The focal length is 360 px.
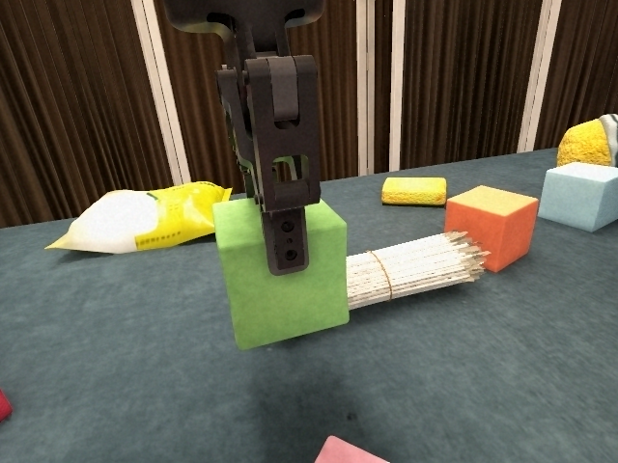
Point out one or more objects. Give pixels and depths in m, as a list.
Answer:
- yellow sponge [436,187]: 0.570 m
- light blue cube [589,201]: 0.451 m
- yellow white bag [158,216]: 0.514 m

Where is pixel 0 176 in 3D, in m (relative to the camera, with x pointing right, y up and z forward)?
(-0.573, 0.103, 0.664)

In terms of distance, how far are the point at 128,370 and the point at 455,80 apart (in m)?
0.87

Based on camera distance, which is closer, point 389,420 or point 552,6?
point 389,420

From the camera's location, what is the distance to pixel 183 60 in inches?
34.82

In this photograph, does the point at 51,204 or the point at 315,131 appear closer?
the point at 315,131

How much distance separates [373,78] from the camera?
39.29 inches

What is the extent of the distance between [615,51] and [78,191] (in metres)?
1.36

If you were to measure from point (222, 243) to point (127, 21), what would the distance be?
0.86 meters

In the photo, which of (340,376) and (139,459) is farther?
(340,376)

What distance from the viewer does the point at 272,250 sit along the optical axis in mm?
184

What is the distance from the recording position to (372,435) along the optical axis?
0.23 m

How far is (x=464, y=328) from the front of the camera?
320mm

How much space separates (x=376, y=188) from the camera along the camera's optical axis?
26.93 inches

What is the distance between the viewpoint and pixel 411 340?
0.31 m

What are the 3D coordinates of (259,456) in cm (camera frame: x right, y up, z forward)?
(-3.2, -14.4, 22.8)

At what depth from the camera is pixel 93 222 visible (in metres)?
0.50

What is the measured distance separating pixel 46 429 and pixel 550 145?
4.153 ft
